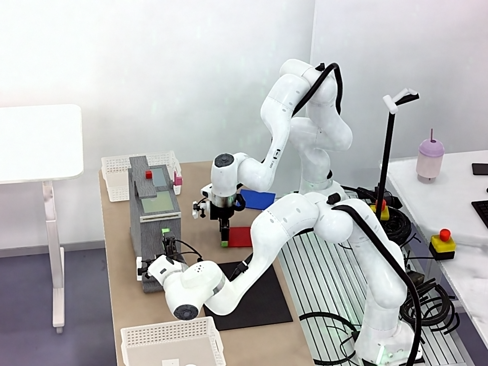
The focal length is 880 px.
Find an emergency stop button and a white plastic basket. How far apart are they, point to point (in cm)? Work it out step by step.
Emergency stop button: at (444, 244), depth ≈ 323.5 cm
White plastic basket: at (118, 193), depth ≈ 334.5 cm
Gap across the image ≈ 122.1 cm
Depth gap = 334.5 - 323.5 = 11.0 cm
Straight-line distance = sqrt(gap across the image^2 + depth gap^2) = sqrt(122.1^2 + 11.0^2) = 122.6 cm
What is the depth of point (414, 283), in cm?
322.3
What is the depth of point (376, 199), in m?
3.652
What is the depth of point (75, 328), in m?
4.068
